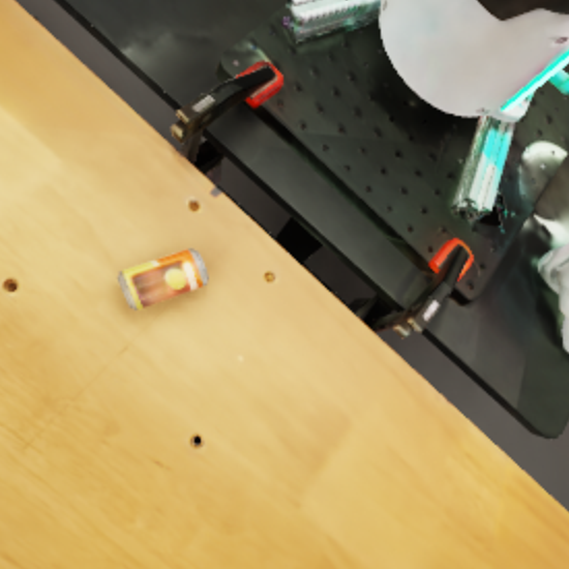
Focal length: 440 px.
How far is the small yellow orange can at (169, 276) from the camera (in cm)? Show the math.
Physical size ≈ 5.3 cm
Endpoints: (124, 292), (204, 265)
Size in pixels = √((204 - 124)² + (292 - 265)²) = 84 px
Depth = focal length × physical size / size in pixels = 440 × 5.3 / 84 = 27.8 cm
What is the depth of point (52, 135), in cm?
31.4
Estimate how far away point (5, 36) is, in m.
0.32
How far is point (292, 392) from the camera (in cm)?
33.5
